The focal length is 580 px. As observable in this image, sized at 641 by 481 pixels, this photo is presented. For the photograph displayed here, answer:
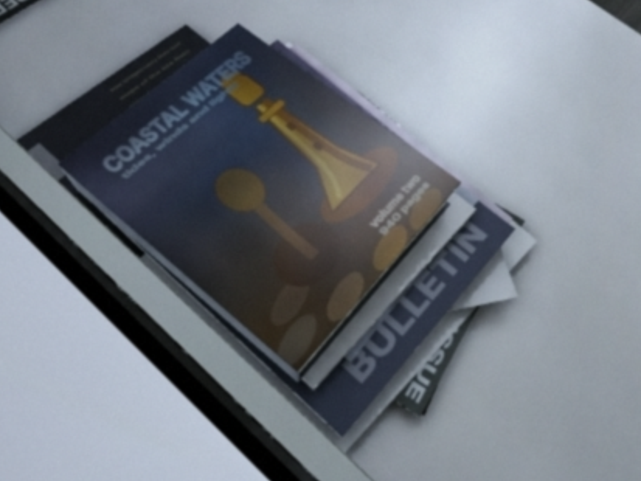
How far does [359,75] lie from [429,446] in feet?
1.182

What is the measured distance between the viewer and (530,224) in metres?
0.536

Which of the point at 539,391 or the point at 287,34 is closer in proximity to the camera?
the point at 539,391

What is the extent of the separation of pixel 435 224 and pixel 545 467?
208mm

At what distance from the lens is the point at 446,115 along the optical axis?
0.580 meters

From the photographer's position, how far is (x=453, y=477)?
444 mm

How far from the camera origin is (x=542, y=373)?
48.0cm

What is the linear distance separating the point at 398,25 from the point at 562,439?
0.439 metres

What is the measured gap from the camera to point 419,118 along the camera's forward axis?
57.6 centimetres

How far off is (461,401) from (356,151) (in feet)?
0.712

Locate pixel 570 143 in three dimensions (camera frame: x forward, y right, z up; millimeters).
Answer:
(576, 255, 99)

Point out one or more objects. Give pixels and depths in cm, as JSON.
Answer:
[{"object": "thick book", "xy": [300, 221], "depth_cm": 43.0}]

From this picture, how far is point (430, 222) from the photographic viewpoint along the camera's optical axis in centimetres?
47.3

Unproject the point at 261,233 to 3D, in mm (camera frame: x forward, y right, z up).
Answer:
(425, -41, 6)

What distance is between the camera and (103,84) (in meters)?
0.554

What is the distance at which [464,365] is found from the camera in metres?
0.479
